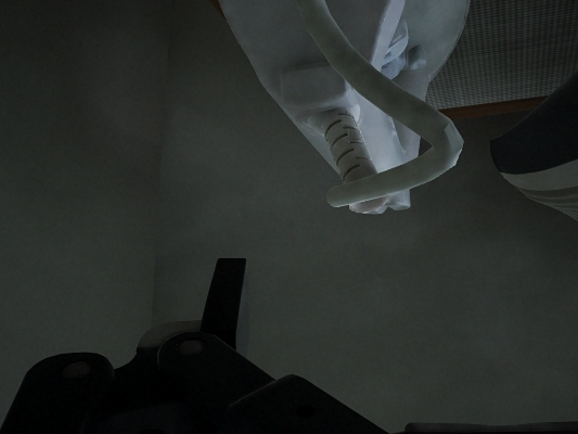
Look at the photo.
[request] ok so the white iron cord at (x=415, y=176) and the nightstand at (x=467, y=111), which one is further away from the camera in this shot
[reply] The nightstand.
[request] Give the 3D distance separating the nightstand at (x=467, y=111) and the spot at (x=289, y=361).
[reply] 30.2 cm.
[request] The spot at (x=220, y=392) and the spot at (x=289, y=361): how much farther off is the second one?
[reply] 55.1 cm.
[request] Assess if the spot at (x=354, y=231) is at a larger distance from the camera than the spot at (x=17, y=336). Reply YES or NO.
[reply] YES.
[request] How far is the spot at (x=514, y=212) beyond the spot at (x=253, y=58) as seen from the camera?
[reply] 37.2 cm.
